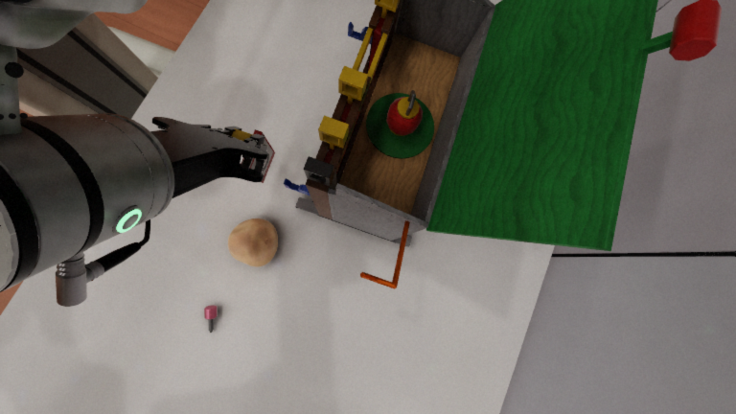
Q: If you stretched a string from the spot at (285, 332) straight to the spot at (594, 147), how long would it be?
(1) 7.8 cm (2) 36.7 cm (3) 17.0 cm
A: (2)
Q: Report the depth difference of the spot at (285, 332) with respect to the spot at (594, 147).
(1) 22.9 cm (2) 47.2 cm (3) 11.1 cm
A: (1)
Q: Estimate the distance between the camera and the spot at (372, 146).
(1) 60.2 cm (2) 31.8 cm
A: (2)
Q: Estimate the real-world distance between the spot at (500, 141) and the spot at (4, 323).
(1) 115.3 cm (2) 56.4 cm
A: (2)
